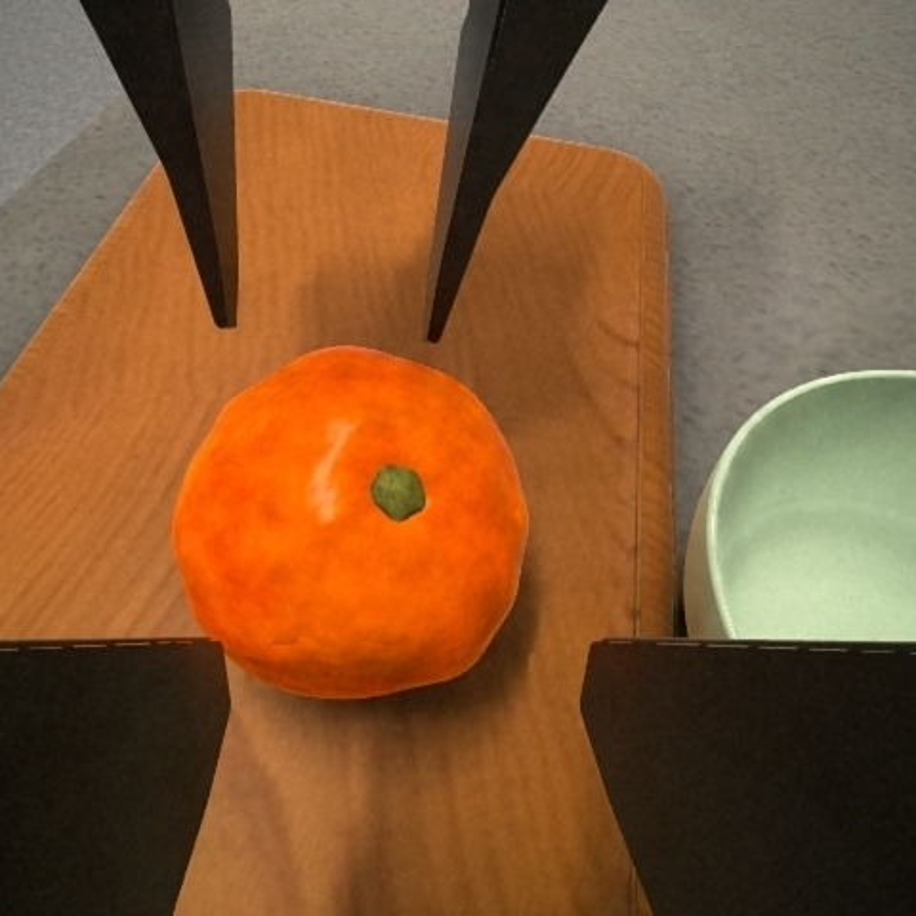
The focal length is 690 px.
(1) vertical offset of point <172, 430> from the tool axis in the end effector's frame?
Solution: The up/down move of the end effector in its own frame that lines it up with point <172, 430> is 2.6 cm down.
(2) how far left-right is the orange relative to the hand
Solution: The left/right gap between the gripper fingers and the orange measures 1.0 cm left.
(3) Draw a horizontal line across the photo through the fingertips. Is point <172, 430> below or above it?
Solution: Point <172, 430> appears above the fingertips in the photo.
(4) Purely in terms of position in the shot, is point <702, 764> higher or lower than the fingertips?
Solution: In the shot, point <702, 764> appears lower than the fingertips.
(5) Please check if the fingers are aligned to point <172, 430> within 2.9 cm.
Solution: No.
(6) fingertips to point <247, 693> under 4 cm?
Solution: No.
